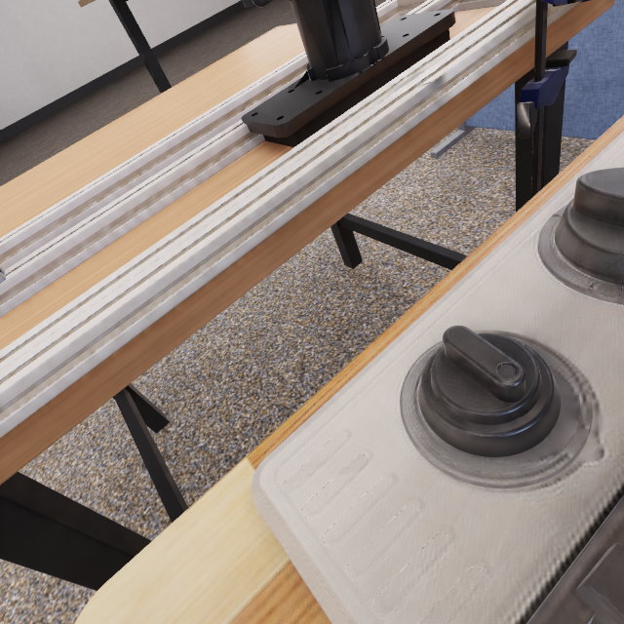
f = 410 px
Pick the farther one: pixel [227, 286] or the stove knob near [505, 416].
pixel [227, 286]

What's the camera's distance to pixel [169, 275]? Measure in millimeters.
218

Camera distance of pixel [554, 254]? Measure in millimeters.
142

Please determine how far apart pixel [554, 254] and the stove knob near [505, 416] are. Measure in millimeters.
72

